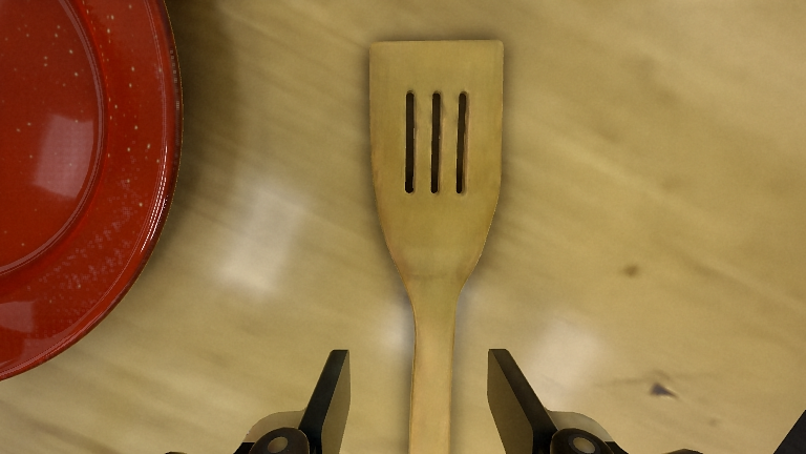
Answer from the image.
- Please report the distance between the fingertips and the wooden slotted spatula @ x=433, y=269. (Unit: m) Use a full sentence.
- The straight-line distance between the gripper tips and the wooden slotted spatula is 0.046 m.
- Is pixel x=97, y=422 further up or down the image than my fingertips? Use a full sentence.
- In the image, pixel x=97, y=422 appears further down.
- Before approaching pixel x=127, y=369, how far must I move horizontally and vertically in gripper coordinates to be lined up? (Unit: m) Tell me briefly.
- Shift 0.148 m left and 0.028 m down.
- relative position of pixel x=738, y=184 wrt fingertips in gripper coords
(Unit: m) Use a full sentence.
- For the jaws to reach pixel x=738, y=184, they need to travel 0.154 m right, 0.067 m up and 0.046 m forward.
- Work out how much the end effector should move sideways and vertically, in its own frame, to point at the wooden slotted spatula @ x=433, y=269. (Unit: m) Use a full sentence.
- It's 0.009 m right and 0.028 m up in the gripper's frame.
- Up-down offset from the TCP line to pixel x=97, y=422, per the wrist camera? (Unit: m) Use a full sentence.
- The up/down move of the end effector in its own frame that lines it up with pixel x=97, y=422 is 0.058 m down.
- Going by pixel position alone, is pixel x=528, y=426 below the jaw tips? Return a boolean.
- True.
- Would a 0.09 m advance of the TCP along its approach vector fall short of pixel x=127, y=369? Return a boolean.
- False
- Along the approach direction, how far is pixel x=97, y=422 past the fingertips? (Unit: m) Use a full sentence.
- The forward offset of pixel x=97, y=422 from the gripper's fingertips along the gripper's pointing direction is 0.045 m.
